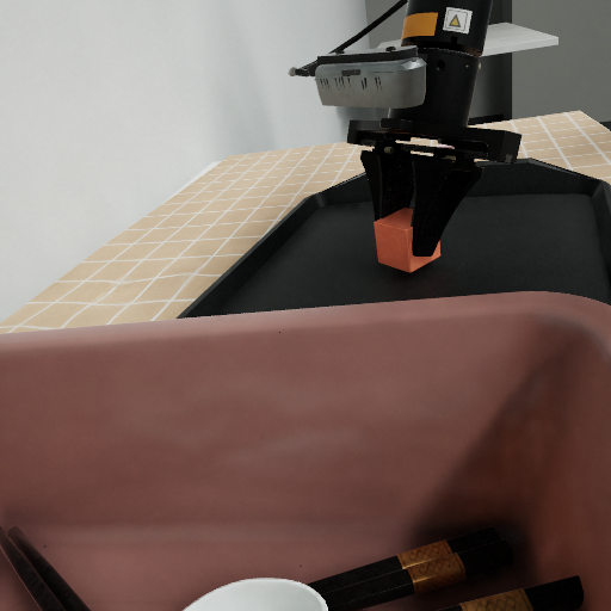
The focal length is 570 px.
So is the black chopstick @ (475, 538) further from the camera than 10 cm, would you say? True or false? -> True
So is the black chopsticks @ (436, 571) further from the camera than 40 cm, would you say? True or false? -> False
So is the orange cube @ (393, 255) further from the camera than 90 cm, would you say? True or false? -> False
So is the spot at (574, 486) further from the camera than 9 cm, would you say? True or false? -> True
